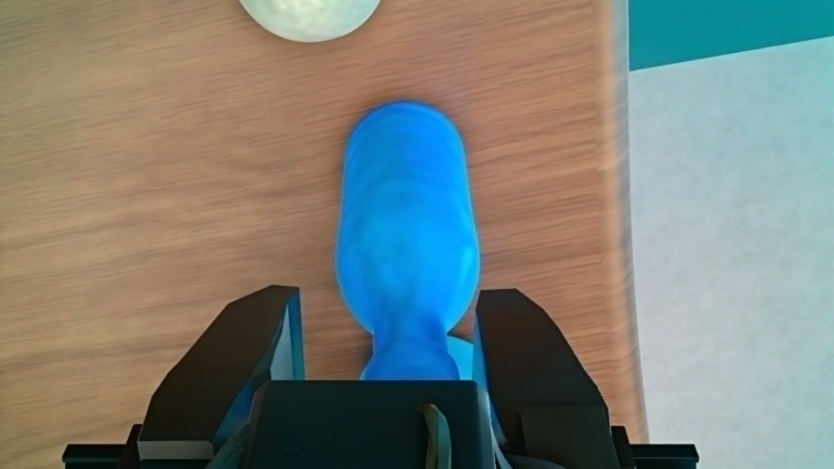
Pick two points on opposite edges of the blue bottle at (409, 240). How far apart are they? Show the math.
True span ~ 3.1 cm
Edge pixels: (337, 240), (478, 240)
Span in the image = 478 - 337 = 141 px
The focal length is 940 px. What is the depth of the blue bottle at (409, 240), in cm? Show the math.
Depth = focal length * true span / span in the image = 940 * 3.1 / 141 = 20.7 cm
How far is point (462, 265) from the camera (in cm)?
19.5
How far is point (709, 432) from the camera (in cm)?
123.6
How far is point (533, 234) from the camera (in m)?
0.28
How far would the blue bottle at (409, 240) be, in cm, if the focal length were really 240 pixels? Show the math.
Depth = focal length * true span / span in the image = 240 * 3.1 / 141 = 5.3 cm
